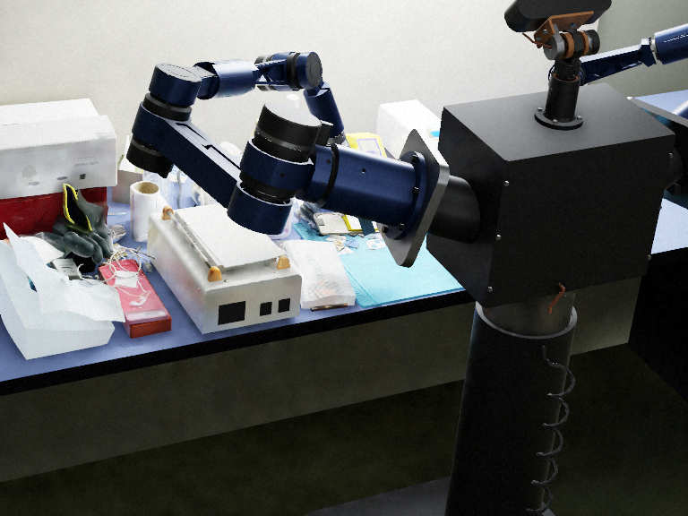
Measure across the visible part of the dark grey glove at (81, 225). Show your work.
True span ≈ 14.2 cm
Endpoints: (77, 195), (88, 272)
Apparent span = √((88 − 77)² + (272 − 195)²) = 78 px
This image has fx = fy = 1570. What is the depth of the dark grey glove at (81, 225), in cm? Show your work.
Depth = focal length × true span / apparent span = 1570 × 14.2 / 78 = 285.8 cm
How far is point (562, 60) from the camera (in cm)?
222.7
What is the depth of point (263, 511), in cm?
347.3
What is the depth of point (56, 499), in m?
3.450
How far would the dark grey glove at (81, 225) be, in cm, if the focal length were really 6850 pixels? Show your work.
Depth = focal length × true span / apparent span = 6850 × 14.2 / 78 = 1247.1 cm
